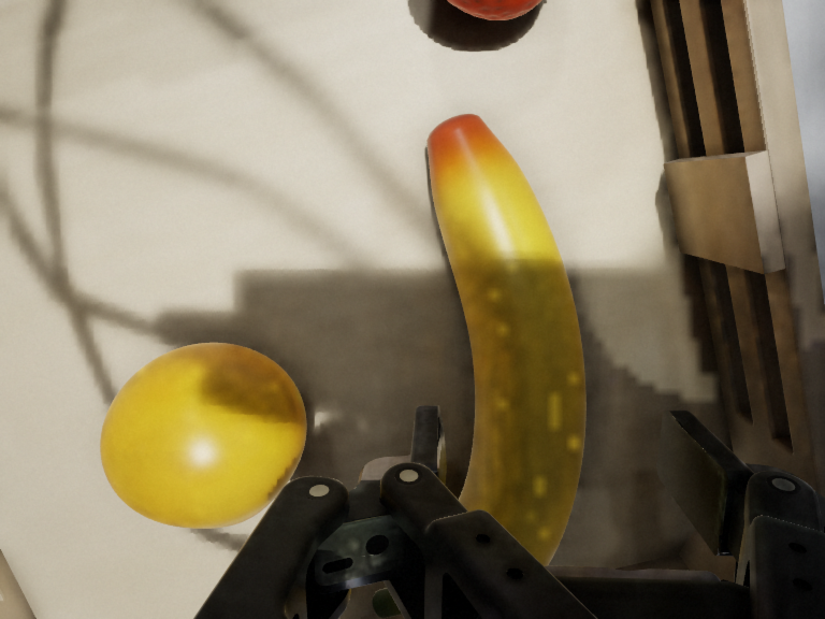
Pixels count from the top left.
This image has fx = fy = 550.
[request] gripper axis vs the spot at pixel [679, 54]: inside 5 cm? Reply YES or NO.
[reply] NO.
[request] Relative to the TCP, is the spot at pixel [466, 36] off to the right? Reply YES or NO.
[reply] NO.
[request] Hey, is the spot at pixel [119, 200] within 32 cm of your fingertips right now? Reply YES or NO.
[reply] YES.
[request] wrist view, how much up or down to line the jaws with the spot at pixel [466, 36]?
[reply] 11.8 cm up.
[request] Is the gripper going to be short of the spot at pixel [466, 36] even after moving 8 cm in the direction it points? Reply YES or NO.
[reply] NO.
